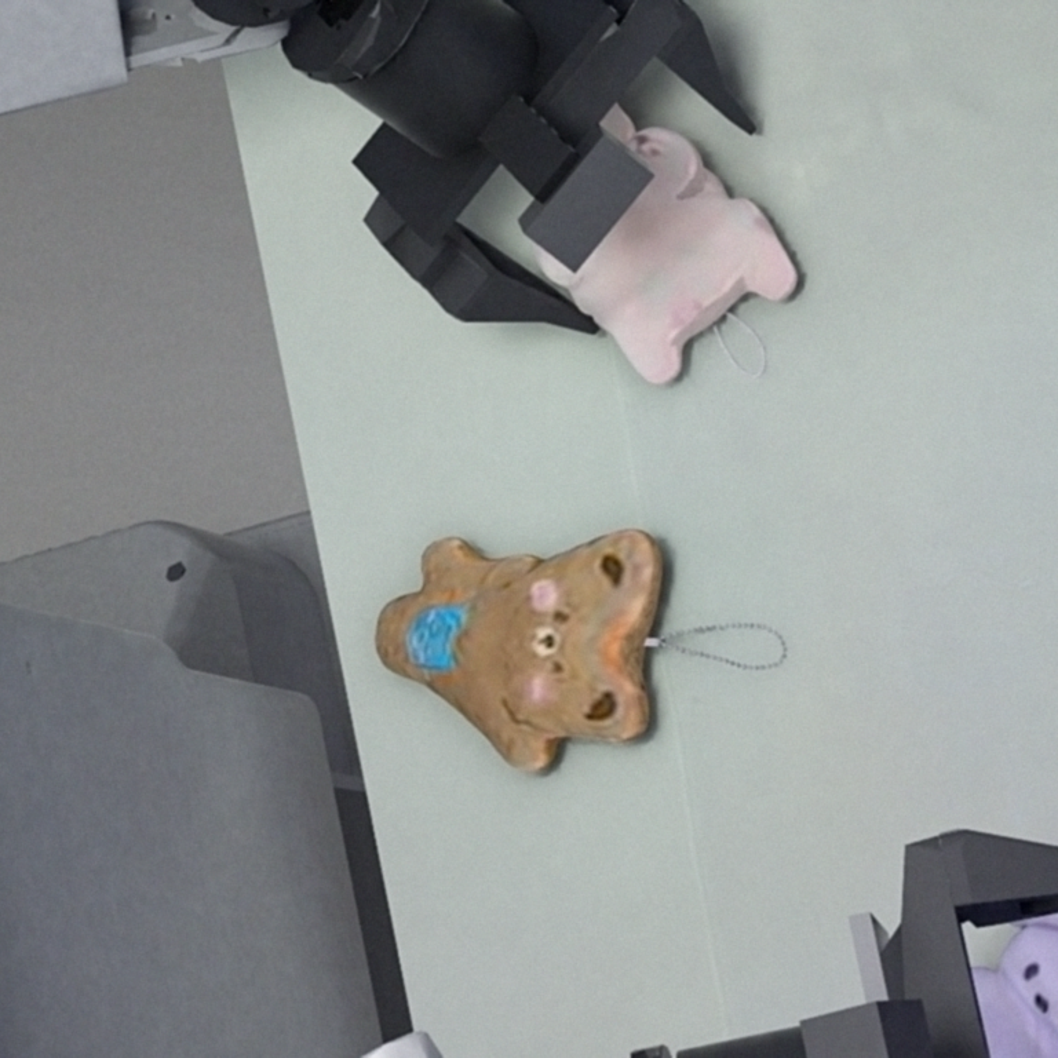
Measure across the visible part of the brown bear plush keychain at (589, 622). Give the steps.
Real size ~ 9.4 cm
Opposite edges: (494, 748), (654, 539)
Apparent size = sqrt((654 - 494)**2 + (748 - 539)**2) = 263 px
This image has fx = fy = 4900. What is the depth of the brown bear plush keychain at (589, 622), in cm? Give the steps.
Depth = focal length * real size / apparent size = 4900 * 9.4 / 263 = 175.1 cm
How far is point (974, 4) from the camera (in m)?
1.73
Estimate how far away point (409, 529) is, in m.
1.79
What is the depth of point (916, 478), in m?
1.72
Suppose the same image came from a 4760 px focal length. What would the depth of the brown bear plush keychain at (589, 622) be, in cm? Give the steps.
Depth = focal length * real size / apparent size = 4760 * 9.4 / 263 = 170.1 cm
